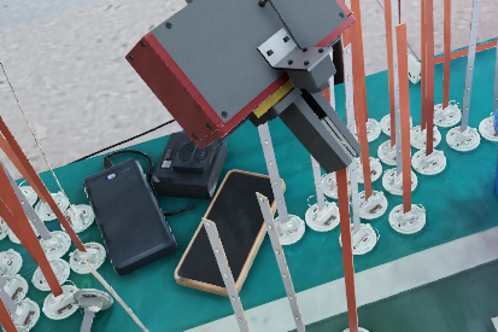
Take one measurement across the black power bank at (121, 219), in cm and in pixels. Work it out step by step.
True size: about 7.4 cm
Edge pixels: (99, 229), (158, 203)
Size in pixels = sqrt((158 - 99)^2 + (229 - 203)^2) = 64 px
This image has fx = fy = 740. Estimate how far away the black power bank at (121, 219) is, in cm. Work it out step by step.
Distance = focal length * true size / size in pixels = 740 * 7.4 / 64 = 85.6 cm
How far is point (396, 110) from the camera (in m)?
0.810
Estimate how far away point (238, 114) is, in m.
0.489
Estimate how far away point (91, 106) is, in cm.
217.5
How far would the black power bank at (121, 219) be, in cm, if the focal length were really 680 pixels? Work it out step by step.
Distance = focal length * true size / size in pixels = 680 * 7.4 / 64 = 78.6 cm
